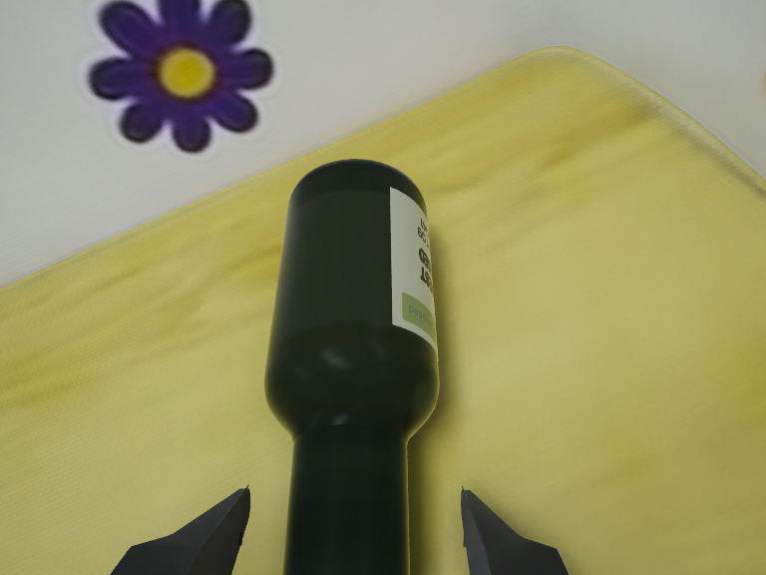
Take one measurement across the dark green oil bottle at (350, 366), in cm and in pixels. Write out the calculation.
Actual size ≈ 4.3 cm
Opposite edges: (265, 366), (437, 366)
Size in the image = 437 - 265 = 172 px
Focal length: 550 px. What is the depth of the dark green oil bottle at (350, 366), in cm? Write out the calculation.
Depth = focal length × actual size / size in the image = 550 × 4.3 / 172 = 13.8 cm
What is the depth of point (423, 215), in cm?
17.0
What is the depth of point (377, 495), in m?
0.118
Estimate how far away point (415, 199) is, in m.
0.169
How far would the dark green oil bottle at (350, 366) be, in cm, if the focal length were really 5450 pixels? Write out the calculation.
Depth = focal length × actual size / size in the image = 5450 × 4.3 / 172 = 136.2 cm
